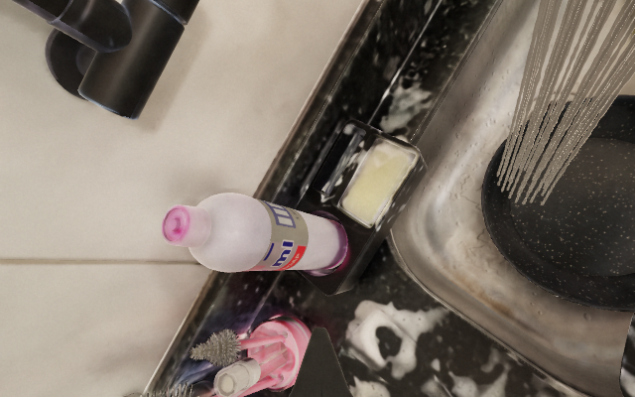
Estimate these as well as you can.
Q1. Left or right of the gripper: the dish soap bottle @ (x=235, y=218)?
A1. Left

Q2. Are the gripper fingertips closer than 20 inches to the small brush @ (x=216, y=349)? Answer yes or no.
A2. Yes

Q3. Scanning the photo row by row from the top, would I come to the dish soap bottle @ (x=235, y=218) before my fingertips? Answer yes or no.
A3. Yes

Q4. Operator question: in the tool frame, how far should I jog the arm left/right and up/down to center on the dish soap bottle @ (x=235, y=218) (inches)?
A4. Left by 2.4 inches, then down by 0.8 inches

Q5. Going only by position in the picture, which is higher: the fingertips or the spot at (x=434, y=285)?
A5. The spot at (x=434, y=285)

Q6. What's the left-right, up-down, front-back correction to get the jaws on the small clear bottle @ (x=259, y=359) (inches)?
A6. Left by 2.6 inches, then down by 9.0 inches, then forward by 6.0 inches

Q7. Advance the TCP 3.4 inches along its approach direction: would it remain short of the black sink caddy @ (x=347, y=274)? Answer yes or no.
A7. Yes

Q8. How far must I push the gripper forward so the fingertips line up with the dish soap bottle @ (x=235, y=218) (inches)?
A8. 4.7 inches

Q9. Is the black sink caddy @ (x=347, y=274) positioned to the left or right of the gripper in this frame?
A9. Right

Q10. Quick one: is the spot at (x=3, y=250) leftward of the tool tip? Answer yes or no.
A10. Yes

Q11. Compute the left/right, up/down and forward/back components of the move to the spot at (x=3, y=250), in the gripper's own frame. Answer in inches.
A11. Left by 8.9 inches, then down by 1.5 inches, then forward by 4.0 inches

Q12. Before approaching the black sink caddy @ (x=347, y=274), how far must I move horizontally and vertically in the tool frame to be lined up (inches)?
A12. Right by 1.4 inches, then down by 6.0 inches

